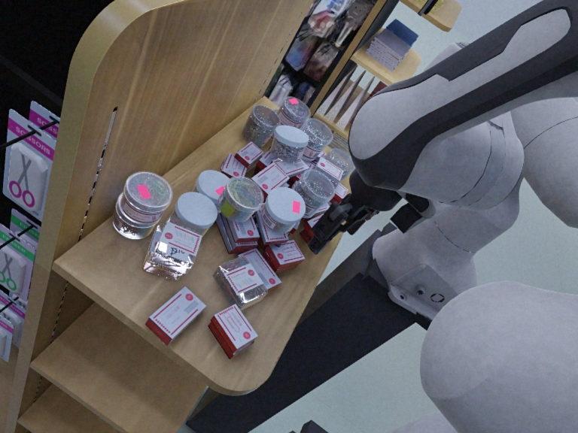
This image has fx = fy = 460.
### What's the distance to the paper clip carton seen at (243, 335) from the camera position? (in centimeters) Digits only.
58.5

### I want the one farther from the camera, the clear clip box seen at (176, 267) or pixel (41, 408).
pixel (41, 408)

### What distance separates pixel (420, 307) from the clear clip box seen at (176, 267)? (in centimeters) Digits only.
44.3

### Which object lies further away from the lens, pixel (345, 245) or pixel (420, 307)?
pixel (345, 245)

### For this photo, is pixel (560, 171) or pixel (226, 405) closer to the camera?
pixel (560, 171)

### Is it the case that pixel (125, 246) lies farther from the camera than pixel (304, 405)?
No

